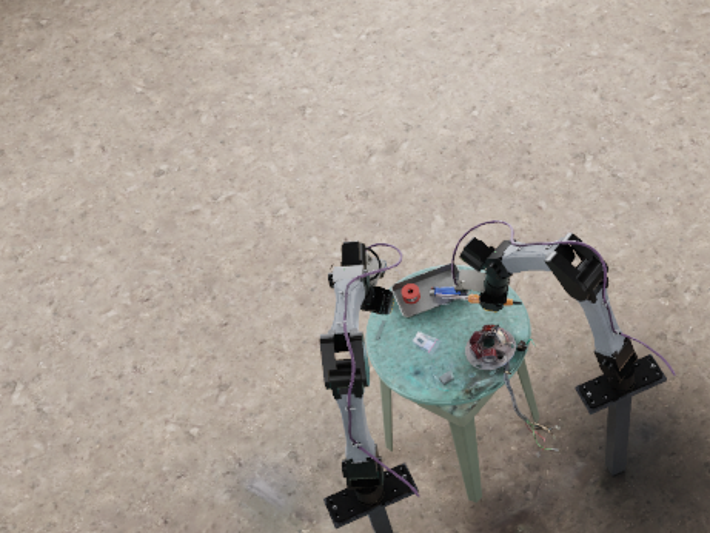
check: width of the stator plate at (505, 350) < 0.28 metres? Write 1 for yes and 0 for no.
1
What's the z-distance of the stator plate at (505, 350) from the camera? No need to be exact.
2.9 metres or so.
